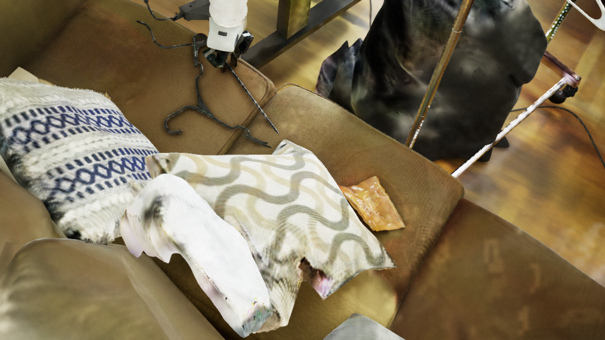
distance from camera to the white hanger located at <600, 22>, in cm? approximately 182 cm
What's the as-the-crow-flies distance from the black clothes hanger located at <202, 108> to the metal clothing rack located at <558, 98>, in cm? approximately 130 cm
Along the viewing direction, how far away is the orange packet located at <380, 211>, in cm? approximately 169 cm
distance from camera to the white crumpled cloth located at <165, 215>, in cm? approximately 127 cm
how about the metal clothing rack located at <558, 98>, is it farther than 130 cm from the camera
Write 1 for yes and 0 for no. 1
